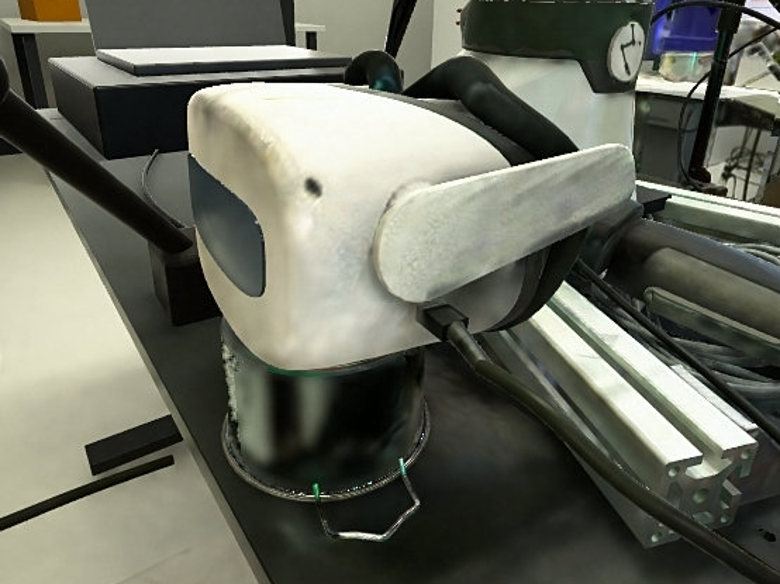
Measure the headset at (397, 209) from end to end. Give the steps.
Physical size ≈ 15.6 cm
Opposite edges: (191, 209), (620, 209)
Size in pixels = 620 - 191 = 429 px
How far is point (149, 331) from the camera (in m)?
0.34
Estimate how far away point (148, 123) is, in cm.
70.1
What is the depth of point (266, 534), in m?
0.21
